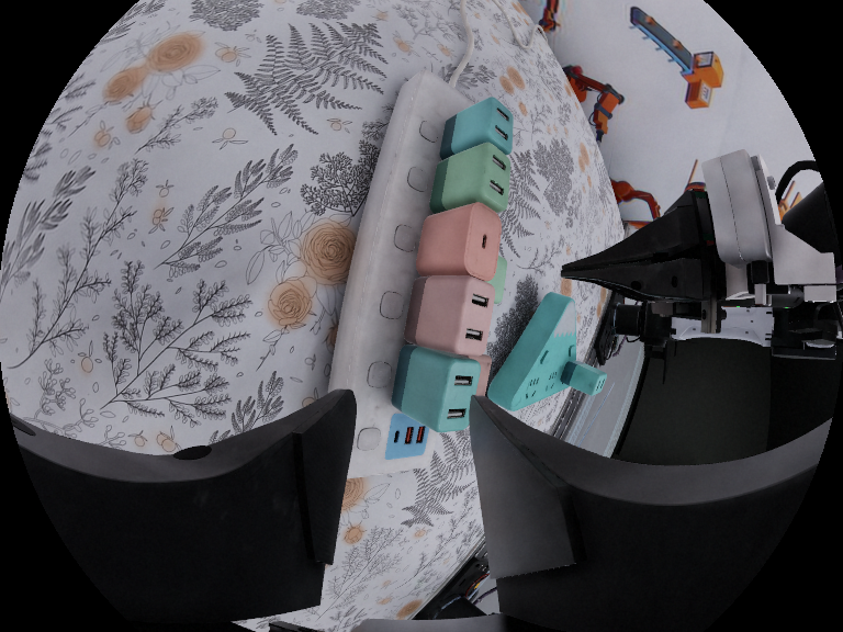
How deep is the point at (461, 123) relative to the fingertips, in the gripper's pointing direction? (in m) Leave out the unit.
0.149
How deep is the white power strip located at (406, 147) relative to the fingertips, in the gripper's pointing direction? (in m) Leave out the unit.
0.137
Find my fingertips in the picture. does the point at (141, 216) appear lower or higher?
higher
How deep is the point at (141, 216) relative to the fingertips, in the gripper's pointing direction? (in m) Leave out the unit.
0.051
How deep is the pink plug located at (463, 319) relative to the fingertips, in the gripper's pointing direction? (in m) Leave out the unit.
0.046
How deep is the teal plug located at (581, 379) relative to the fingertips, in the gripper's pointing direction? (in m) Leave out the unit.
0.114
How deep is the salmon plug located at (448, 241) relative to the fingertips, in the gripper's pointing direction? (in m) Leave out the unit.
0.084
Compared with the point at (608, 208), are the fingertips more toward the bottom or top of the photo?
bottom
